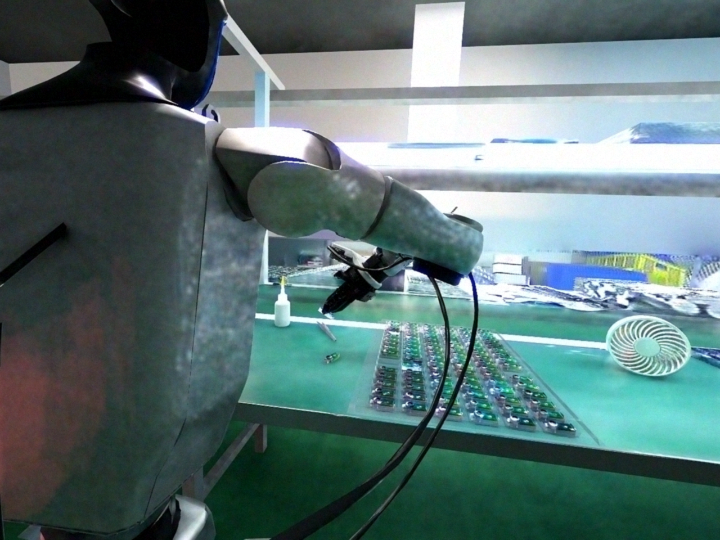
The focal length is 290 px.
Q: If I'm looking through this camera, how far away is the clear component tray at <535, 406> (centimetres)? Tell me briefly.
A: Maybe 38.8 cm.
Q: distance the clear component tray at <535, 406> and the white fan at <655, 341>
[centimetres] Tell me briefly.
A: Roughly 30.6 cm.
Q: So how far away from us is the white fan at <655, 341> in this picture (centimetres)? Tell me briefly.
A: It's 50.2 cm away.
